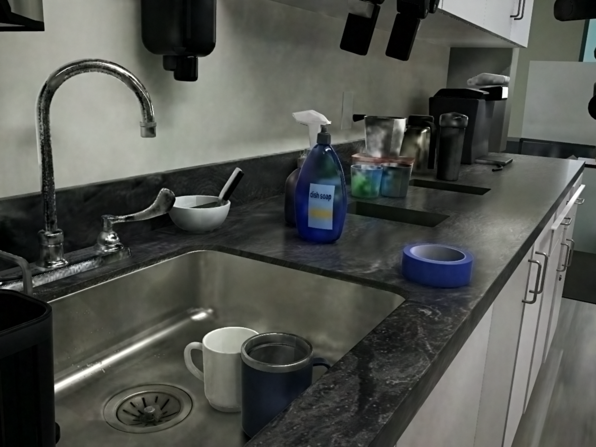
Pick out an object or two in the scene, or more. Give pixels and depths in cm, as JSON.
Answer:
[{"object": "blue dish soap bottle", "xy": [318, 206], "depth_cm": 98.9}, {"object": "cold water lever", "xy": [163, 199], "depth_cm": 89.6}, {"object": "multicoloured cup", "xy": [365, 181], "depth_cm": 140.3}, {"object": "black cylindrical container", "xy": [452, 131], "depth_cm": 169.3}]

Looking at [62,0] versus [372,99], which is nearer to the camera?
[62,0]

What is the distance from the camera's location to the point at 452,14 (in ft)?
4.589

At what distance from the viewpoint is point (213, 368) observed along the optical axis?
71.8cm

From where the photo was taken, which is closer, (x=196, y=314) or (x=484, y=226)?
(x=196, y=314)

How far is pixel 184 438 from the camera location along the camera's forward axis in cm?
68.0

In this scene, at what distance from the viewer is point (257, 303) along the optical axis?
0.956 meters

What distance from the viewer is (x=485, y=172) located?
1.943 m

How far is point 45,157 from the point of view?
75.4 centimetres

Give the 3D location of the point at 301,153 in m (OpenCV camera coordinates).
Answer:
(0.009, -0.188, 1.491)

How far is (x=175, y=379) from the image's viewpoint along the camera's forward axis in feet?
2.666

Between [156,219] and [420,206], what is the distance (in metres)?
0.649

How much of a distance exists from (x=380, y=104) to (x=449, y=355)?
4.702ft

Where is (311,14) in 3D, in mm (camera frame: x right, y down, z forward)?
(36, -547, 1458)

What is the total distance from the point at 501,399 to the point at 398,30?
106.2 centimetres

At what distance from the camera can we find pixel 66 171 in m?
0.882

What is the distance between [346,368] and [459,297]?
0.905ft

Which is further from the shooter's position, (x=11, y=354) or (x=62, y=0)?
(x=62, y=0)
